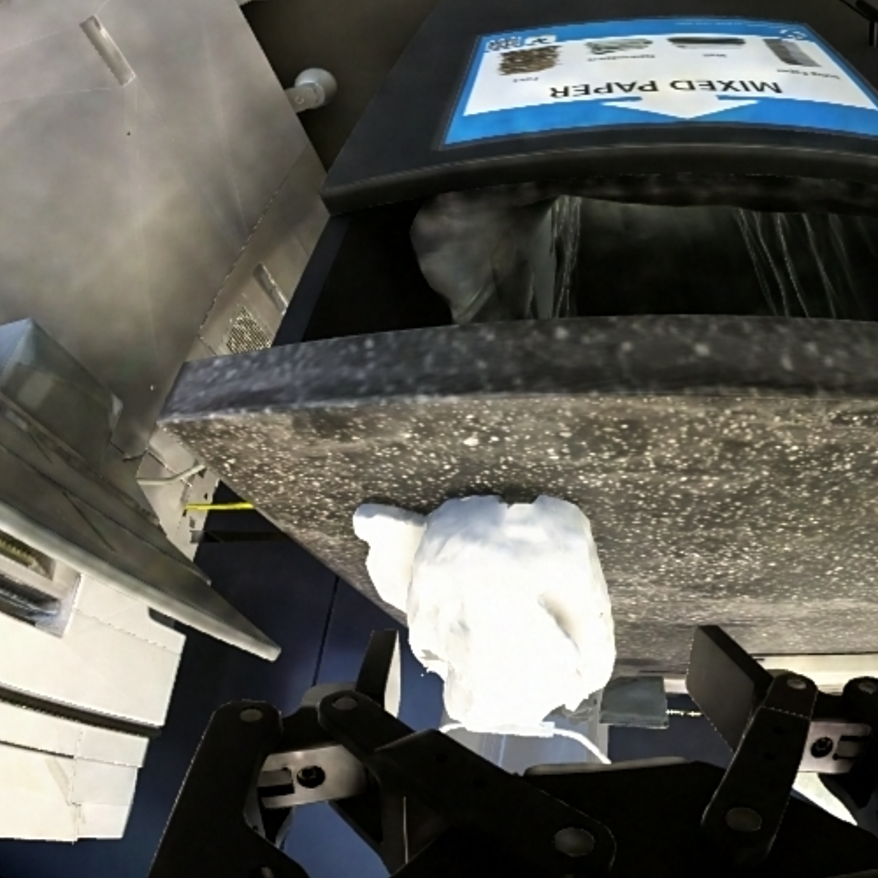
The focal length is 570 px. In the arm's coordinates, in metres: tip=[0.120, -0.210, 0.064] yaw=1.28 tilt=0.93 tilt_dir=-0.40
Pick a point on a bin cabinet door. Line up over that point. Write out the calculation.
Bin cabinet door: pixel (813, 113)
Where the gripper would land: (560, 450)
Offset right in the image: about 0.138 m
Offset up in the image: about 0.063 m
Image right, in the arm's axes = (cos(yaw), sin(yaw)) = (cos(1.28), sin(1.28)) = (0.287, 0.958)
Image up, in the arm's axes = (-sin(yaw), cos(yaw)) = (-0.958, 0.287)
Move = offset right * image right + offset up * image up = 0.138 * (0.287, 0.958) + 0.063 * (-0.958, 0.287) = (-0.021, 0.150) m
Goal = tip + move = (0.120, -0.210) + (-0.021, 0.150) = (0.099, -0.060) m
Length of the move = sqrt((-0.021)^2 + 0.150^2) = 0.151 m
Lined up already (within 0.02 m)? 0.151 >= 0.02, so no
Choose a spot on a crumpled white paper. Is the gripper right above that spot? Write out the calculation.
Crumpled white paper: pixel (545, 638)
Where the gripper would land: (560, 450)
Offset right in the image: about 0.006 m, after correcting for the viewing angle (in raw pixels, the point is left of the landing spot)
Offset up in the image: about -0.038 m
Image right, in the arm's axes = (cos(yaw), sin(yaw)) = (cos(1.28), sin(1.28)) = (0.287, 0.958)
Image up, in the arm's axes = (-sin(yaw), cos(yaw)) = (-0.958, 0.287)
Move = offset right * image right + offset up * image up = 0.006 * (0.287, 0.958) + (-0.038) * (-0.958, 0.287) = (0.038, -0.005) m
Goal = tip + move = (0.120, -0.210) + (0.038, -0.005) = (0.158, -0.215) m
Length of the move = sqrt(0.038^2 + (-0.005)^2) = 0.038 m
Lined up (within 0.02 m)? 0.038 >= 0.02, so no
